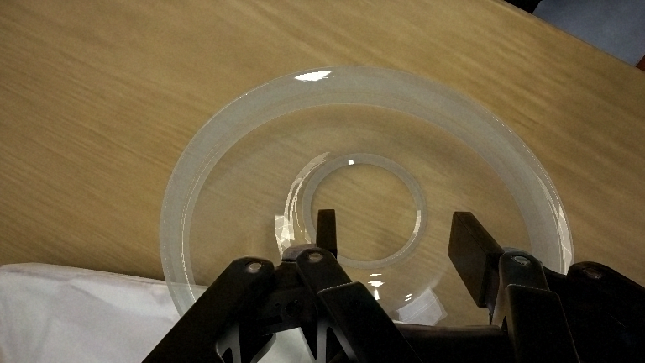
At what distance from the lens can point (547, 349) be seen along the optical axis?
81 millimetres

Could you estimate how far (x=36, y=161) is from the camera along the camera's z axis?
0.276m

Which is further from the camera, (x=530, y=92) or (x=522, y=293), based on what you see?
(x=530, y=92)

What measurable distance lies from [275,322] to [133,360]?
0.668 ft

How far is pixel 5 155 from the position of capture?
280 mm

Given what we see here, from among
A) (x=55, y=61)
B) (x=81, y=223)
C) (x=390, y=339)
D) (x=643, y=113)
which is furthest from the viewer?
(x=81, y=223)

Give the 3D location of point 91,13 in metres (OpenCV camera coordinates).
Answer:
(-0.138, -0.101, 0.233)

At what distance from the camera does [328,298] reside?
9.6cm

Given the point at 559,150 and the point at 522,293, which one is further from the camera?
the point at 559,150

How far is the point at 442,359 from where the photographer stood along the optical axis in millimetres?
86

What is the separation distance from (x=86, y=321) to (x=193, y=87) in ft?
0.574

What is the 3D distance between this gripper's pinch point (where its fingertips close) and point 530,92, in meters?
0.105

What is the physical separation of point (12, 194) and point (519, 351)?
34.4cm

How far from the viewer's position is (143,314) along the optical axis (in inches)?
10.20

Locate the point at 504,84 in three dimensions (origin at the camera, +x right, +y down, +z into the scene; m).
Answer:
(0.094, -0.050, 0.201)

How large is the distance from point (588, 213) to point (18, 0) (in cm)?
35.7

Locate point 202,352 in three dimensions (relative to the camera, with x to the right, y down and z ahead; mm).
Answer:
(-26, 37, 84)

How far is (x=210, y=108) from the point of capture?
0.237m

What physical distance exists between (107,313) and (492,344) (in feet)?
0.842

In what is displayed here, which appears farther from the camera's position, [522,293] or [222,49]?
[222,49]

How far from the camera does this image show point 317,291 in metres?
0.104

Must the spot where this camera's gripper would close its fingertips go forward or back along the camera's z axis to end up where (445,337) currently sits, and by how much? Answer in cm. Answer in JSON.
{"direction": "back", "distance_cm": 7.8}

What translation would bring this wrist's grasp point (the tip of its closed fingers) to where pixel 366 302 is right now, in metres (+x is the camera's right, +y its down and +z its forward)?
(-0.020, 0.009, -0.077)

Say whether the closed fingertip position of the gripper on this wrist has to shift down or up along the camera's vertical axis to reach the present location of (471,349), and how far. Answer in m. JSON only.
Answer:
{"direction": "down", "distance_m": 0.019}

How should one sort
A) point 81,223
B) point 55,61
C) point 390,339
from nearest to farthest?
point 390,339 < point 55,61 < point 81,223

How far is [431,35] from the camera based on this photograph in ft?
0.658

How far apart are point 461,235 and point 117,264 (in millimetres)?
253
